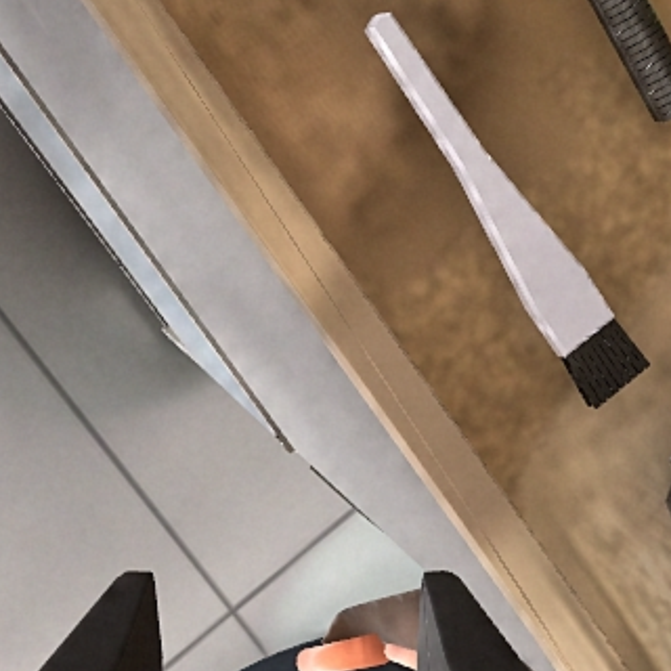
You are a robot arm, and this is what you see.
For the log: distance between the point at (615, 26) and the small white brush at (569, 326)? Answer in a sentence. The vector from the point at (615, 26) to the small white brush at (569, 326) has a length of 1.9 inches.
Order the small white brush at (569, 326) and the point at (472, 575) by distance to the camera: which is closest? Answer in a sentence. When the small white brush at (569, 326) and the point at (472, 575) are compared by distance to the camera, the closer is the small white brush at (569, 326).
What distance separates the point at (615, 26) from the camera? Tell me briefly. The point at (615, 26) is at a depth of 7.1 inches.
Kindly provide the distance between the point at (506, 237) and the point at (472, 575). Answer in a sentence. Taking depth into account, the point at (506, 237) and the point at (472, 575) are 3.1 inches apart.
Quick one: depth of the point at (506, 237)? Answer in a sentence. Seen from the camera, the point at (506, 237) lies at a depth of 7.0 inches.
